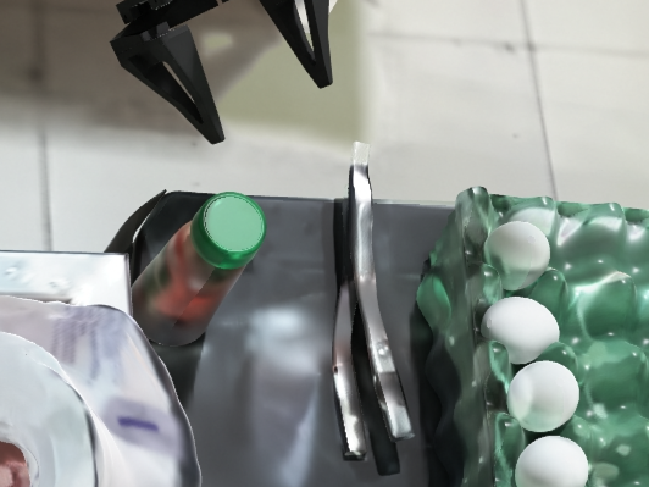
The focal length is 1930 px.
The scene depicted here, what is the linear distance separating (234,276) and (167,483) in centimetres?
28.7

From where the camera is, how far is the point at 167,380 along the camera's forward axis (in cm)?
94.4

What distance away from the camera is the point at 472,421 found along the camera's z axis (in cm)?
121.8

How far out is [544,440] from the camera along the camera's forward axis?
3.862ft

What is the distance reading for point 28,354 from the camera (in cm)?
82.0

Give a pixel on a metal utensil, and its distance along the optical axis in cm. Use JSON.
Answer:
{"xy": [356, 444], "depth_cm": 125.2}

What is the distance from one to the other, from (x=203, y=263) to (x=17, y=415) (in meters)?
0.335

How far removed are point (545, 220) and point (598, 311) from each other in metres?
0.069

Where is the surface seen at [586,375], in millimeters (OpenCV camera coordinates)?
(168, 85, 1240)

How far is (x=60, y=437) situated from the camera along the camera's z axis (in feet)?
2.626

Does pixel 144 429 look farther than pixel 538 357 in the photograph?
No

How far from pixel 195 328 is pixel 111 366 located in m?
0.319

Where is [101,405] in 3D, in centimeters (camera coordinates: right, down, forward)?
(-10.2, 7.4, 88.6)

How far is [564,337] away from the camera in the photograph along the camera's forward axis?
4.134ft

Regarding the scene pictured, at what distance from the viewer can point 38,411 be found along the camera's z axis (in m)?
0.811

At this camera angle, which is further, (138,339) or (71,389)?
(138,339)

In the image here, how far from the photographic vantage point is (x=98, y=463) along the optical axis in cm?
78.9

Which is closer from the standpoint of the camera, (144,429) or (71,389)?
(71,389)
